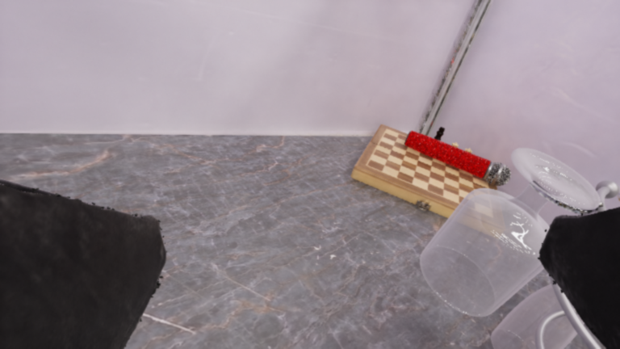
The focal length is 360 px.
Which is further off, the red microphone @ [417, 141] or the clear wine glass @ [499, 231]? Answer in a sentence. As for the red microphone @ [417, 141] and the clear wine glass @ [499, 231], the farther away is the red microphone.
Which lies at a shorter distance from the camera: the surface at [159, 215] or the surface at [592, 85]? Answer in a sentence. Of the surface at [159, 215] and the surface at [592, 85], the lower depth value goes to the surface at [159, 215].
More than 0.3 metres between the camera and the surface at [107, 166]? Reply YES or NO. YES
